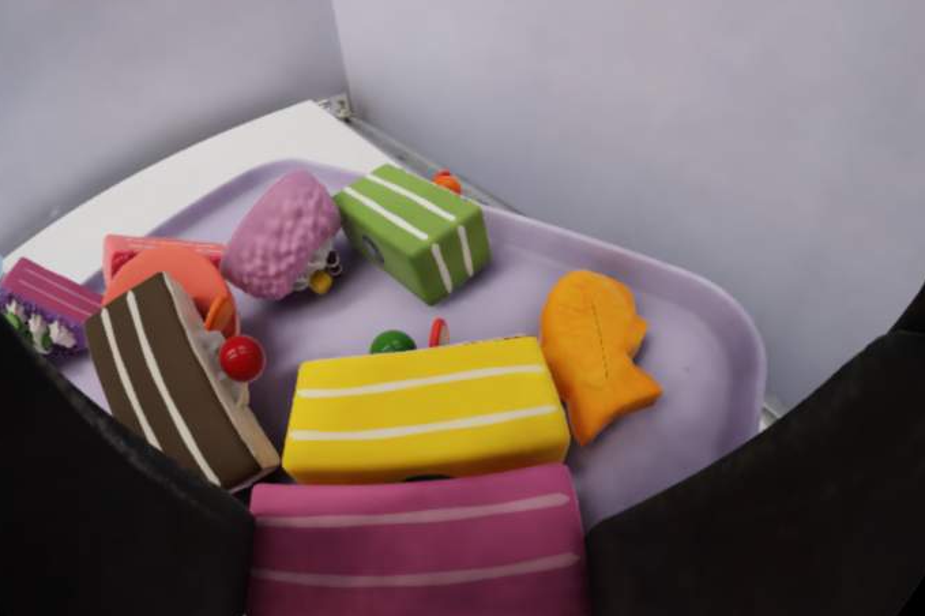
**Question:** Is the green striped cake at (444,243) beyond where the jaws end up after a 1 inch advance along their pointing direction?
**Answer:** yes

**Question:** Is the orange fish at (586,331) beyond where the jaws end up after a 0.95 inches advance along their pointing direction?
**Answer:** yes

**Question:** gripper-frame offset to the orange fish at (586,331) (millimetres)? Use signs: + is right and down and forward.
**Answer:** (49, -32, 48)

